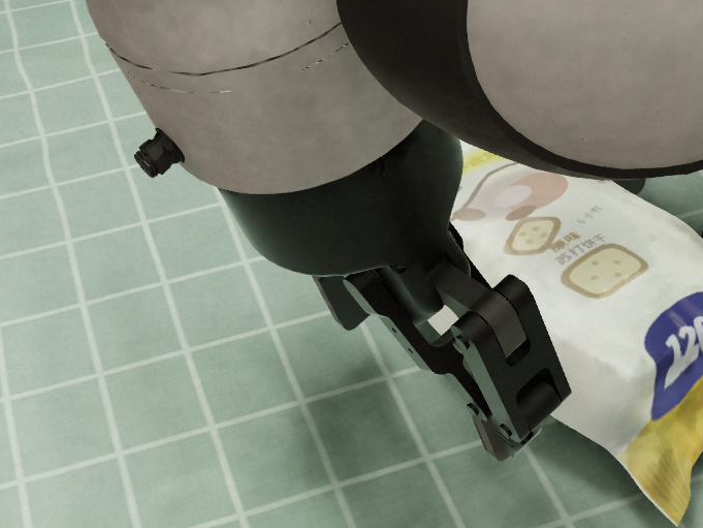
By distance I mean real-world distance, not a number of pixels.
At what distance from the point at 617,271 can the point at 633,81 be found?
302 millimetres

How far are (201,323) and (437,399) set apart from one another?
0.375ft

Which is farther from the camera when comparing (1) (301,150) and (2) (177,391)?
(2) (177,391)

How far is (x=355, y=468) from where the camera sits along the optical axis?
0.466m

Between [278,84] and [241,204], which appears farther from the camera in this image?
[241,204]

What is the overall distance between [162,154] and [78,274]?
0.830ft

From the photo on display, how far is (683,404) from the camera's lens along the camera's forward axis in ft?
1.478

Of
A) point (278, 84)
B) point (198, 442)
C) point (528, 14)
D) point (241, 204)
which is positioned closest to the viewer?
point (528, 14)

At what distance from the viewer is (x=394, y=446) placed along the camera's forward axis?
0.473 meters

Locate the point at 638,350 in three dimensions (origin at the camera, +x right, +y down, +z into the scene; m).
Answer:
(0.108, 0.032, 0.443)

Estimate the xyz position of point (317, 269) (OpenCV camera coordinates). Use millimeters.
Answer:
(-10, 2, 359)

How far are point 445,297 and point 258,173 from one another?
82 mm

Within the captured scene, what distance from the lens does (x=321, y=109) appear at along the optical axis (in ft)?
0.982

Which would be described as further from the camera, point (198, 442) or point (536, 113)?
point (198, 442)

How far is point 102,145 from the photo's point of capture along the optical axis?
637mm

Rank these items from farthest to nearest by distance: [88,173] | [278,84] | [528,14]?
[88,173] → [278,84] → [528,14]

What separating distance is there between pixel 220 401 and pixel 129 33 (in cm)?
23.6

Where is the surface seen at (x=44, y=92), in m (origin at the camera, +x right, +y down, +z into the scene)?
(-0.172, -0.096, 0.678)

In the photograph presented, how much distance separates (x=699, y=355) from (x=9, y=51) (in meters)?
0.454

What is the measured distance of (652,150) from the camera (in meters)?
0.192

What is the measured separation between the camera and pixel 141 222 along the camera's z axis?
1.927 ft

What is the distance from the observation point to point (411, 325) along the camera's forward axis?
39.0 cm

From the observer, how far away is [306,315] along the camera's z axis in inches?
20.93
